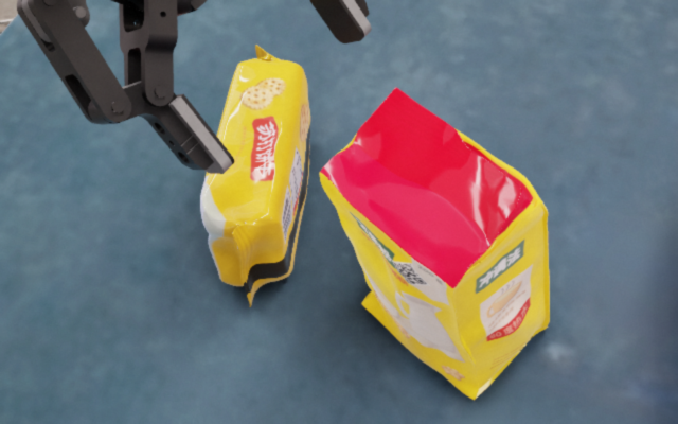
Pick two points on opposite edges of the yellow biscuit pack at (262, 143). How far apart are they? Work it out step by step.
True size ≈ 15.0 cm
Opposite edges: (236, 285), (278, 59)
Apparent size = sqrt((278 - 236)^2 + (285 - 59)^2) = 230 px
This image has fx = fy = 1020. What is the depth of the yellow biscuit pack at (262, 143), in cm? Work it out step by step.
Distance = focal length * true size / apparent size = 1020 * 15.0 / 230 = 66.5 cm
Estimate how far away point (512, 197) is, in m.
0.48
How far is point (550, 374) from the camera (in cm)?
61.7
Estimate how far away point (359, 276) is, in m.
0.67
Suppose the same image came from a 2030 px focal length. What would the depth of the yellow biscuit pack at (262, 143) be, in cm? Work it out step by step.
Distance = focal length * true size / apparent size = 2030 * 15.0 / 230 = 132.4 cm
